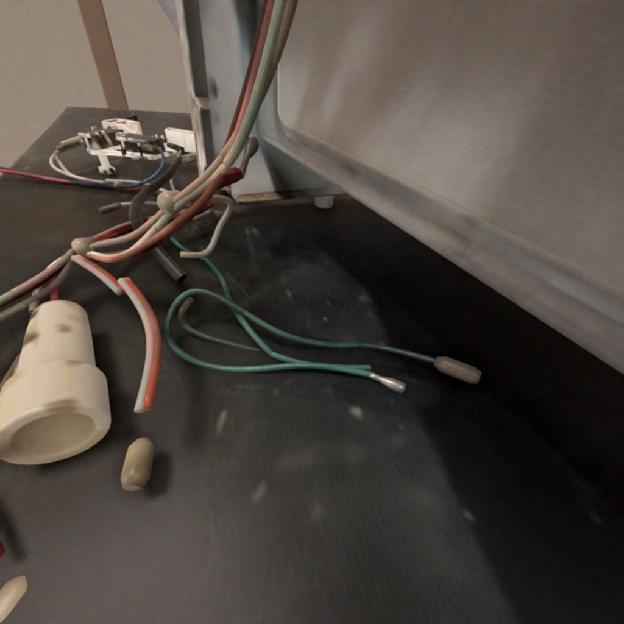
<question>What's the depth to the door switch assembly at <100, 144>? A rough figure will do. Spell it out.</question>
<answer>Twenty-two centimetres</answer>
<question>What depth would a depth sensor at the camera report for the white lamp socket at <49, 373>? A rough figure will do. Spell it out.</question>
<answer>Seven centimetres</answer>
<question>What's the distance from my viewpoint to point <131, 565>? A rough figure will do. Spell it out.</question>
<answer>Six centimetres</answer>
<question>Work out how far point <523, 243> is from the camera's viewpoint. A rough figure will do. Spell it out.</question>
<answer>Six centimetres</answer>
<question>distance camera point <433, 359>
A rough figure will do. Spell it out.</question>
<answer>Eleven centimetres</answer>
